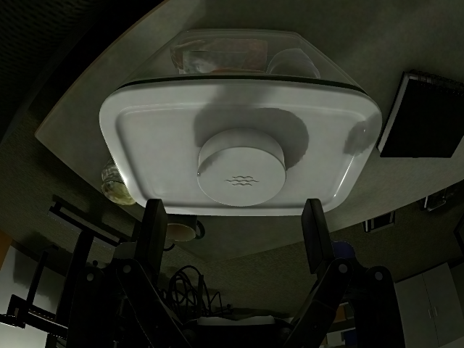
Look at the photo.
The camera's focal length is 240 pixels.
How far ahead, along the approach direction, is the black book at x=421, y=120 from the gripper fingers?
The approach-axis offset between the TCP and the black book at x=421, y=120 is 14.9 cm.
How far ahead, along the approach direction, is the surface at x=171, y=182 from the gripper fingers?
The approach-axis offset between the TCP and the surface at x=171, y=182 is 1.6 cm.
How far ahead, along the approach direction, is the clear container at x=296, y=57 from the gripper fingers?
The approach-axis offset between the TCP and the clear container at x=296, y=57 is 6.0 cm.
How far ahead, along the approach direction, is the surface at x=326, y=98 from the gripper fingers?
The approach-axis offset between the TCP and the surface at x=326, y=98 is 1.0 cm.
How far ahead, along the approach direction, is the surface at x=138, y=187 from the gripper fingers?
The approach-axis offset between the TCP and the surface at x=138, y=187 is 1.3 cm.
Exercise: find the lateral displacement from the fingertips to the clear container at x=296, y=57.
The lateral move that lines the hand up with the clear container at x=296, y=57 is 4.0 cm right.
